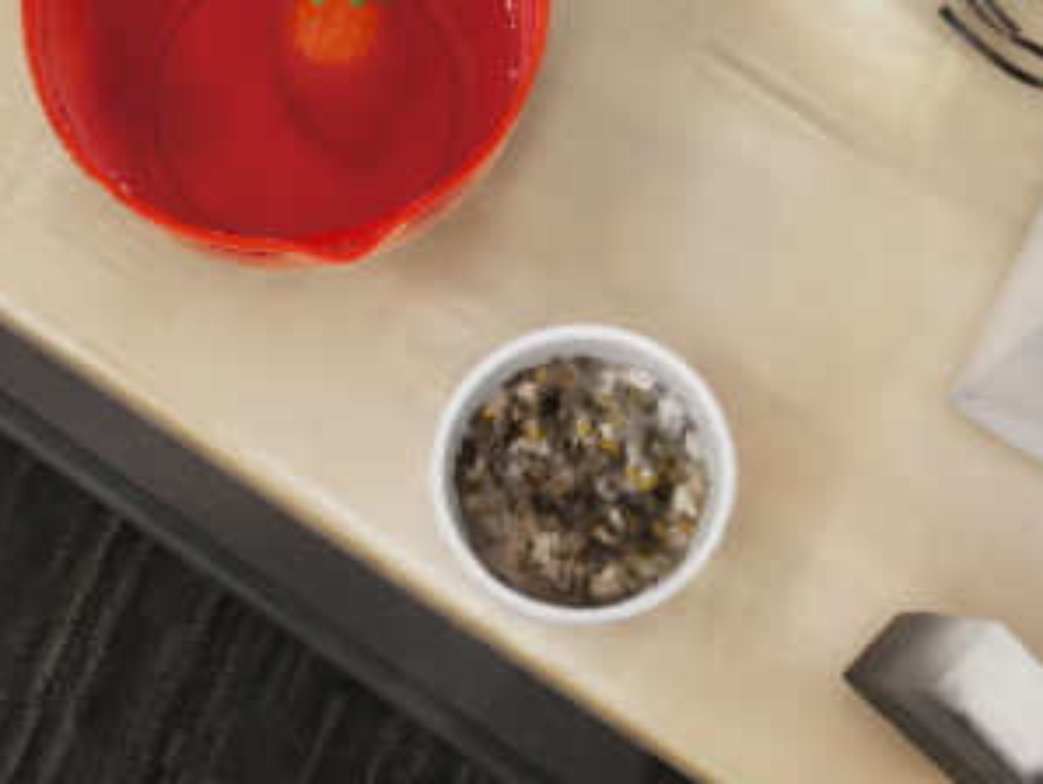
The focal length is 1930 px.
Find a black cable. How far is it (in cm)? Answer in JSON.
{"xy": [992, 12], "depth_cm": 58.4}
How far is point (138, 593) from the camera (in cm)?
154.7
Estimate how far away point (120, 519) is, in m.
1.555
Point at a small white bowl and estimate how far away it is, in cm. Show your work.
Position in the image: (656, 358)
Endpoints: (431, 477), (734, 477)
Apparent size = 734 - 431 = 303 px
Real size ~ 8.0 cm
Distance from the camera = focal length * real size / apparent size = 1930 * 8.0 / 303 = 51.0 cm
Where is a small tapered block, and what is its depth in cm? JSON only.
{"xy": [1002, 719], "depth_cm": 49.3}
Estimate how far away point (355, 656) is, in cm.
154.2
